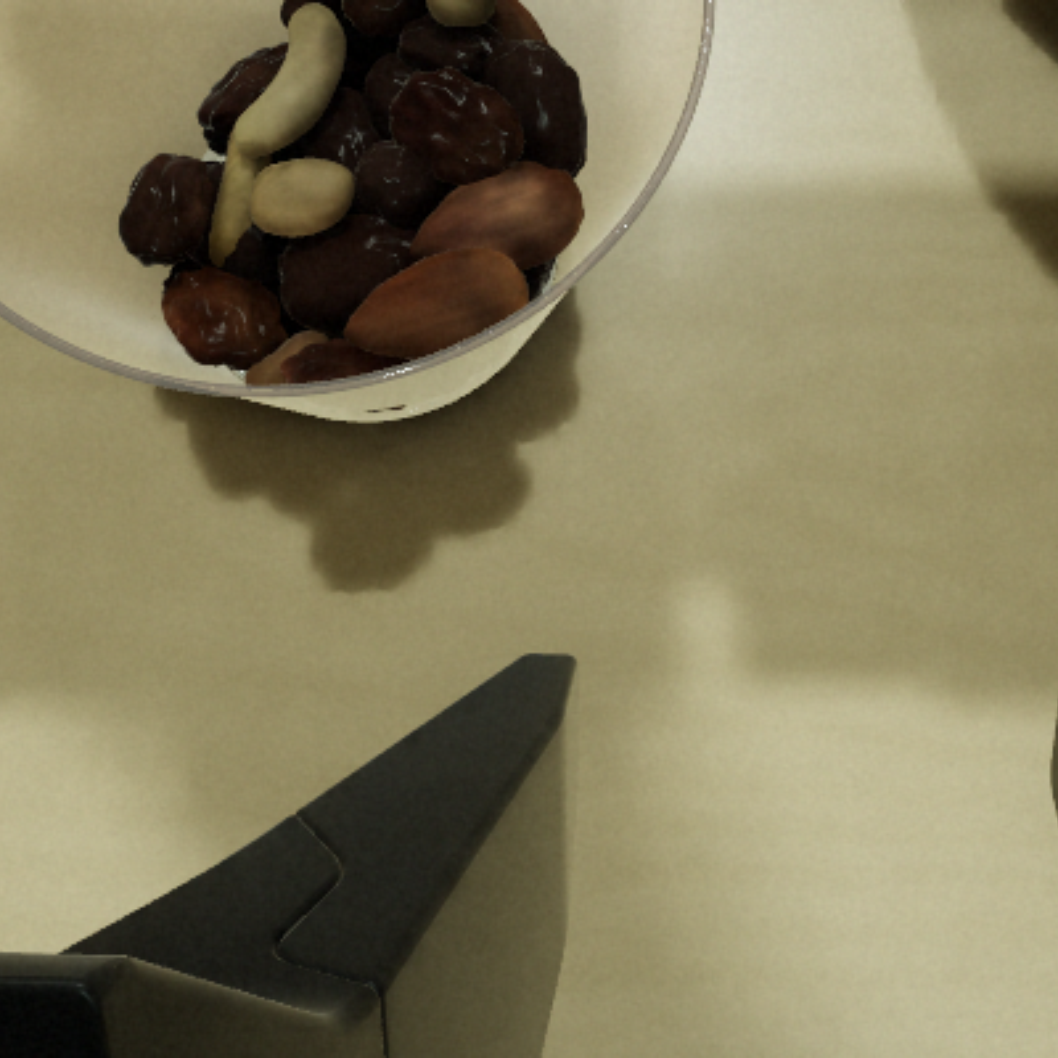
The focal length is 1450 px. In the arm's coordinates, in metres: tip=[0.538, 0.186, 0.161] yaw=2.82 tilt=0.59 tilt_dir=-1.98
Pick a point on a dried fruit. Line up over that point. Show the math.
Dried fruit: at (443, 104)
Spot straight below the gripper: (706, 775)
Error right in the picture ≈ -0.037 m
Error up in the picture ≈ 0.080 m
Picture right, in the arm's axes = (cos(yaw), sin(yaw)) = (cos(2.82), sin(2.82)) = (-0.949, 0.316)
Picture up, in the arm's axes = (-sin(yaw), cos(yaw)) = (-0.316, -0.949)
Move = error right × picture right + error up × picture up = -0.037 × (-0.949, 0.316) + 0.080 × (-0.316, -0.949) = (0.010, -0.088) m
Goal = tip + move = (0.538, 0.186) + (0.010, -0.088) = (0.548, 0.098) m
Distance to move = √(0.010² + (-0.088)²) = 0.089 m
Lined up already (within 0.02 m)? 0.089 ≥ 0.02, so no
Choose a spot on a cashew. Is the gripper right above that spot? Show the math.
Cashew: at (321, 67)
Spot straight below the gripper: (706, 775)
Error right in the picture ≈ -0.054 m
Error up in the picture ≈ 0.087 m
Picture right, in the arm's axes = (cos(yaw), sin(yaw)) = (cos(2.82), sin(2.82)) = (-0.949, 0.316)
Picture up, in the arm's axes = (-sin(yaw), cos(yaw)) = (-0.316, -0.949)
Move = error right × picture right + error up × picture up = -0.054 × (-0.949, 0.316) + 0.087 × (-0.316, -0.949) = (0.024, -0.100) m
Goal = tip + move = (0.538, 0.186) + (0.024, -0.100) = (0.562, 0.086) m
Distance to move = √(0.024² + (-0.100)²) = 0.103 m
Lined up (within 0.02 m)? 0.103 ≥ 0.02, so no
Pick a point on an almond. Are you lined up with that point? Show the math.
Almond: at (501, 220)
Spot straight below the gripper: (706, 775)
Error right in the picture ≈ -0.030 m
Error up in the picture ≈ 0.067 m
Picture right, in the arm's axes = (cos(yaw), sin(yaw)) = (cos(2.82), sin(2.82)) = (-0.949, 0.316)
Picture up, in the arm's axes = (-sin(yaw), cos(yaw)) = (-0.316, -0.949)
Move = error right × picture right + error up × picture up = -0.030 × (-0.949, 0.316) + 0.067 × (-0.316, -0.949) = (0.007, -0.073) m
Goal = tip + move = (0.538, 0.186) + (0.007, -0.073) = (0.545, 0.113) m
Distance to move = √(0.007² + (-0.073)²) = 0.073 m
Lined up (within 0.02 m)? 0.073 ≥ 0.02, so no
